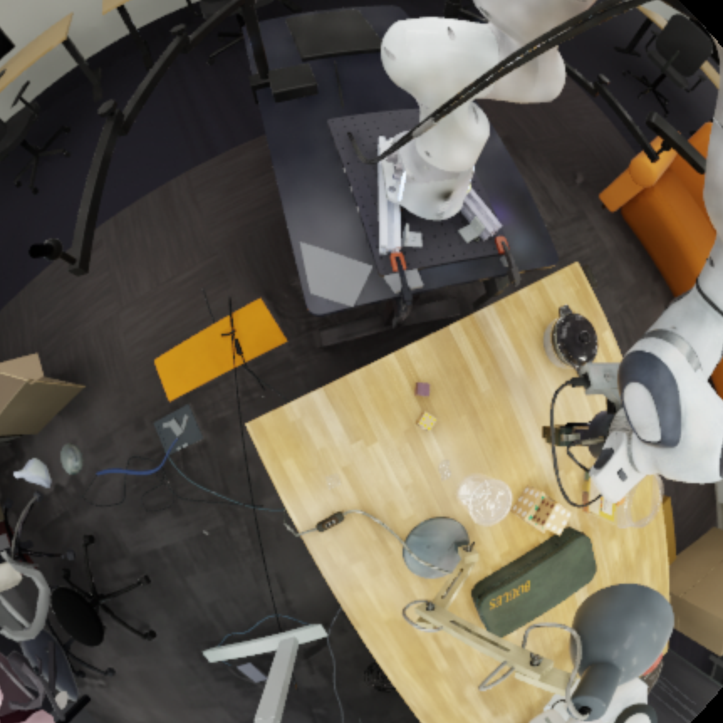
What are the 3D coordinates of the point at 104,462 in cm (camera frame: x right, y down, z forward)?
(-126.8, 50.2, 133.5)

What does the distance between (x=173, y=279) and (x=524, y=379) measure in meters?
1.53

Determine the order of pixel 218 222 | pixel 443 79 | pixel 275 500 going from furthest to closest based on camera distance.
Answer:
pixel 218 222, pixel 275 500, pixel 443 79

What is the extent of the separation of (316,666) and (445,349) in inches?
66.56

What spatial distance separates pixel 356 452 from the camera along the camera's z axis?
0.69m

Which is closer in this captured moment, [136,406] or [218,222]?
[136,406]

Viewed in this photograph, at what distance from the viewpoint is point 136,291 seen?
145.1cm

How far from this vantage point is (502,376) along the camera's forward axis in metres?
0.72

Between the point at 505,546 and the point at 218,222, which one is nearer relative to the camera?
the point at 505,546

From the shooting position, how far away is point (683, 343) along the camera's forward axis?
243 mm

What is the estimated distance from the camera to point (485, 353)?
0.72 meters

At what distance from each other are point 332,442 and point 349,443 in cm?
3.4

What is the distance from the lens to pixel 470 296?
151.7 centimetres

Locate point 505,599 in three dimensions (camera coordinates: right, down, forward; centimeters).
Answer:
(32.6, 51.4, 58.7)

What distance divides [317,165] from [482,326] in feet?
1.72

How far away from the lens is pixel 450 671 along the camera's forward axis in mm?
621

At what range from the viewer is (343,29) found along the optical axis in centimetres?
77.4
